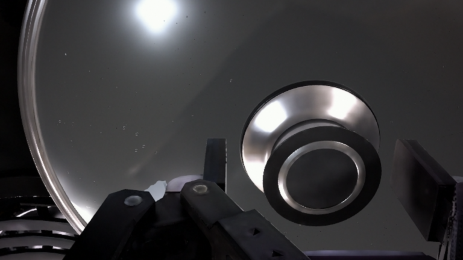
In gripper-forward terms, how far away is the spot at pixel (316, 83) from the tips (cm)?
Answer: It's 0.9 cm.
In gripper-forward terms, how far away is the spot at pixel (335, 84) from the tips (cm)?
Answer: It's 1.0 cm.
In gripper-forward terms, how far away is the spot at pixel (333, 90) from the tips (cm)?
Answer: It's 0.7 cm.
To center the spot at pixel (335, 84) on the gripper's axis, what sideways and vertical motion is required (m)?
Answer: It's 0.011 m right and 0.027 m up in the gripper's frame.
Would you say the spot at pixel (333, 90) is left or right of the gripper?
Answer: Confirmed: right.
